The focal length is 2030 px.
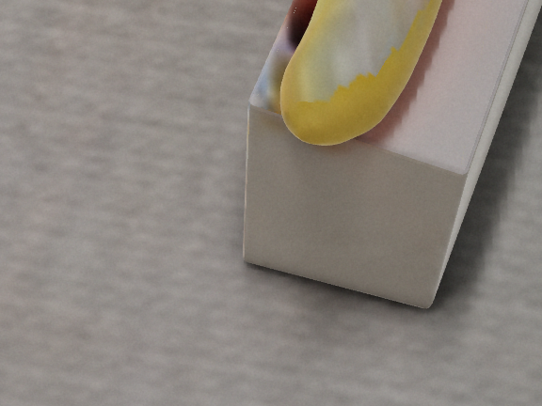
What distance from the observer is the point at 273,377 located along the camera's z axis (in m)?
0.383

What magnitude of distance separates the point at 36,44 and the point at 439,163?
0.381 feet

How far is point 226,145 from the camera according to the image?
16.44 inches

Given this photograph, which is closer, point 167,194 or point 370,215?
point 370,215

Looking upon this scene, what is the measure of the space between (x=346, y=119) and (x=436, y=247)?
0.038 metres

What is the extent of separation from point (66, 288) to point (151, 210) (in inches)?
0.97

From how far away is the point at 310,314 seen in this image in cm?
39.1

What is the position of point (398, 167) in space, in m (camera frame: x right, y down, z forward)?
(0.023, -0.006, 0.362)

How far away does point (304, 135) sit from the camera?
1.151ft

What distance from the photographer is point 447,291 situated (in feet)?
1.288

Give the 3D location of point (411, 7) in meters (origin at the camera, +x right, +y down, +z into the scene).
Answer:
(0.025, -0.034, 0.357)

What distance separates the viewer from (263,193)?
38.2 cm

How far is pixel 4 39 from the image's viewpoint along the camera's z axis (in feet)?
1.439

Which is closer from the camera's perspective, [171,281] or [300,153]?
[300,153]

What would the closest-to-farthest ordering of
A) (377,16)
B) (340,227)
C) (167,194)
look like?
(377,16) → (340,227) → (167,194)

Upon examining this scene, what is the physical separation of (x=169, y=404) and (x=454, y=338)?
2.17 inches

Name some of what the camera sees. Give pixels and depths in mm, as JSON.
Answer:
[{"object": "yellow rubber chicken", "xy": [333, 97], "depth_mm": 347}]

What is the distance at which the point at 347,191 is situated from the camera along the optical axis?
37.2cm
